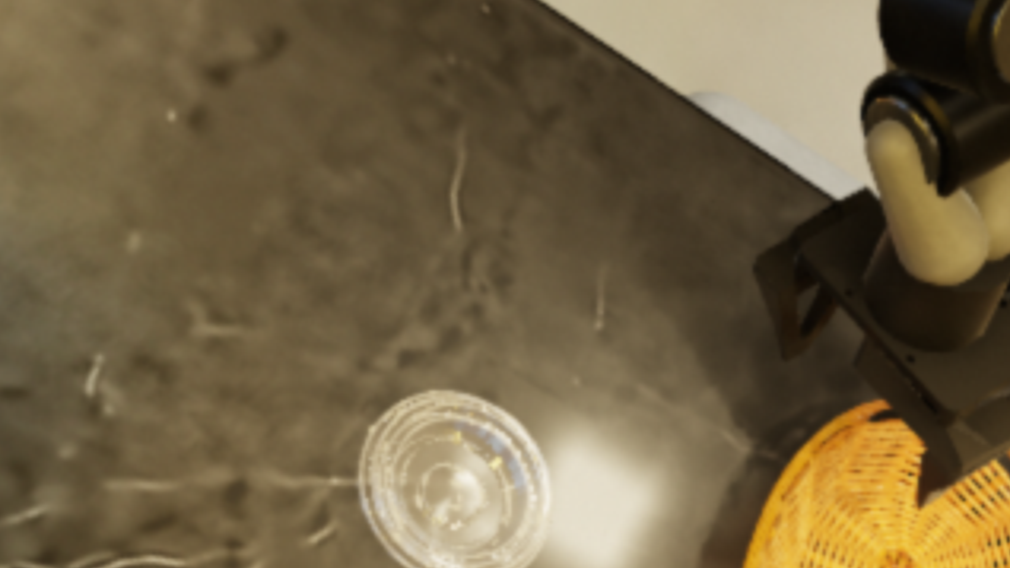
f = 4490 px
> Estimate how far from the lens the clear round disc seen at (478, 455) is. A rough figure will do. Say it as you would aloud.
two hundred one centimetres
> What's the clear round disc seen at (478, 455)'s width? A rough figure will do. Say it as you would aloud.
eight centimetres
